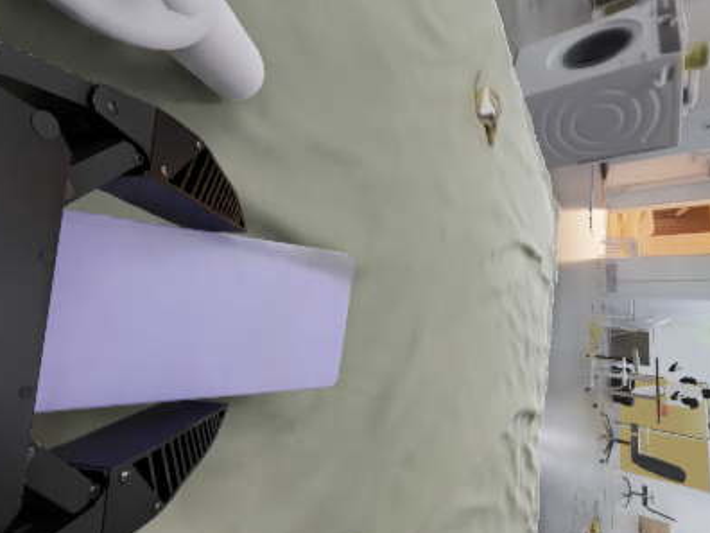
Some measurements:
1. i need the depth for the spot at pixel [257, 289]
~183 millimeters
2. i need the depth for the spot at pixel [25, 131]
~68 millimeters
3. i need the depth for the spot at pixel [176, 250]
~155 millimeters
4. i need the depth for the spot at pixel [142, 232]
~145 millimeters
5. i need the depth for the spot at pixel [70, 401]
~127 millimeters
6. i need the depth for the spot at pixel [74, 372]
~128 millimeters
